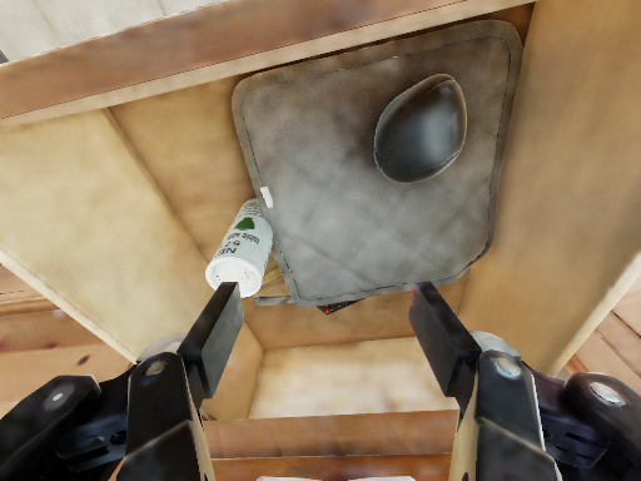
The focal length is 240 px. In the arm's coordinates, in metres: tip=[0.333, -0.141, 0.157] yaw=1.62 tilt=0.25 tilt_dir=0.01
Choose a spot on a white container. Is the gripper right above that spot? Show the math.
White container: at (252, 232)
Where the gripper would land: (324, 181)
Error right in the image ≈ -0.060 m
Error up in the image ≈ -0.028 m
Image right, in the arm's axes = (cos(yaw), sin(yaw)) = (cos(1.62), sin(1.62)) = (-0.049, 0.999)
Image up, in the arm's axes = (-sin(yaw), cos(yaw)) = (-0.999, -0.049)
Move = error right × image right + error up × image up = -0.060 × (-0.049, 0.999) + (-0.028) × (-0.999, -0.049) = (0.031, -0.059) m
New position = tip + move = (0.333, -0.141) + (0.031, -0.059) = (0.364, -0.200) m
Length of the move = √(0.031² + (-0.059)²) = 0.067 m
Lined up (within 0.02 m)? 0.067 ≥ 0.02, so no
